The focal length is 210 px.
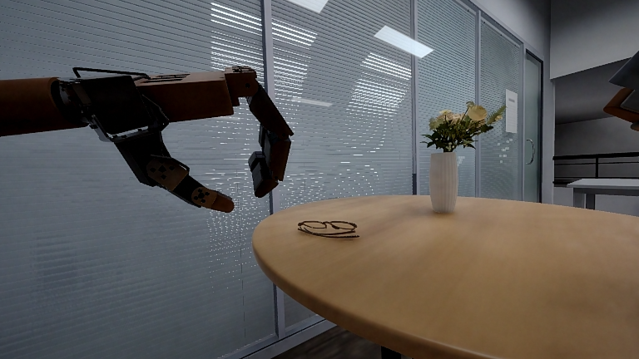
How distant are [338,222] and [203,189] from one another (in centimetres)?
28.6

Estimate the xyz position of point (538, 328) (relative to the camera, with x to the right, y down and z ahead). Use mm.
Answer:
(194, 132, 182)

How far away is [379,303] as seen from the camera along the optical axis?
223 millimetres

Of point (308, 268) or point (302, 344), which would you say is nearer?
point (308, 268)

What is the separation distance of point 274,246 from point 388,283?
22.7cm

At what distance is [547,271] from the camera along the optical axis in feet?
0.91

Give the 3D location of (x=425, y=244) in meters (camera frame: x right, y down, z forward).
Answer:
(0.200, 0.123, 0.387)

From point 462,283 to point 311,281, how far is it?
18.9 cm

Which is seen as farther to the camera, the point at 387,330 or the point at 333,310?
the point at 333,310

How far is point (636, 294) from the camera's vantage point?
8.78 inches

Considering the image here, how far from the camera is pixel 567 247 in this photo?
354mm

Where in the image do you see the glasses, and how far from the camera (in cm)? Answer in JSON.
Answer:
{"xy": [307, 223], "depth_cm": 49.7}

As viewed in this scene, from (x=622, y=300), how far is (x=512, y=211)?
50.5 centimetres

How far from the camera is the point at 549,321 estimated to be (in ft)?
0.62

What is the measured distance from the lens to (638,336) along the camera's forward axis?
0.17m

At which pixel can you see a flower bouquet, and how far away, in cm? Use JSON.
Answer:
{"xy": [474, 123], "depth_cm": 56.3}

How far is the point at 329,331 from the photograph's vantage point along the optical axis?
1127 millimetres

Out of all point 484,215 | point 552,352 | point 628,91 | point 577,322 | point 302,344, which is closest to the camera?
point 552,352

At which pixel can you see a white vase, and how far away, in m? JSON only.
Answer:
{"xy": [443, 185], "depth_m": 0.628}

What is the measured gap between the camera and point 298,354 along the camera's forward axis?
0.99 m
